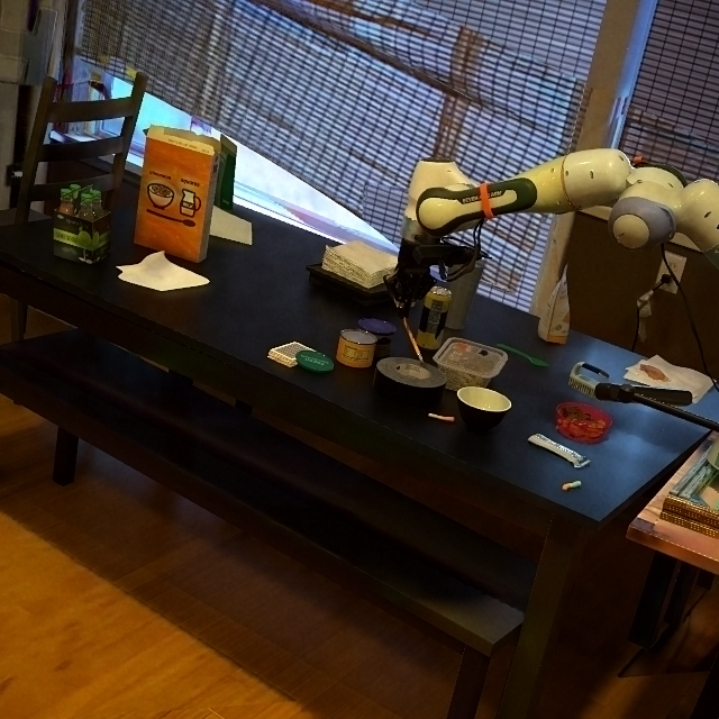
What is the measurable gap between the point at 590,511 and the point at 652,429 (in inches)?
19.55

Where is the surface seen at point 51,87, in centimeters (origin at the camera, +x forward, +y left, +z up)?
(355.5, 87.7, 77.5)

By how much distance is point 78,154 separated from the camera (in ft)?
12.405

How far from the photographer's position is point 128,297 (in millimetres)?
2923

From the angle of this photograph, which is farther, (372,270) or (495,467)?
(372,270)

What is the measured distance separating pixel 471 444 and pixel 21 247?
128.6 centimetres

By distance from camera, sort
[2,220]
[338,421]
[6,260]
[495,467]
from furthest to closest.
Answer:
1. [2,220]
2. [6,260]
3. [338,421]
4. [495,467]

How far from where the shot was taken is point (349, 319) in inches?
120.58

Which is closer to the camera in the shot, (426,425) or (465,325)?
(426,425)

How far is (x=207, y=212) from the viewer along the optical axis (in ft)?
10.509

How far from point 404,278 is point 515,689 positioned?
87.7cm

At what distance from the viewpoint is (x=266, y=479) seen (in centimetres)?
283.8

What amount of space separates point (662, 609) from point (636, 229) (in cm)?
136.8

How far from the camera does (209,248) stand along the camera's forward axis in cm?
336.5

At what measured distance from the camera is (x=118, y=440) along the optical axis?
2908 mm

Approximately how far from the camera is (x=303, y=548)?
2.634m

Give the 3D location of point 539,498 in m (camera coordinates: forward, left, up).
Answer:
(2.373, -0.342, -0.263)
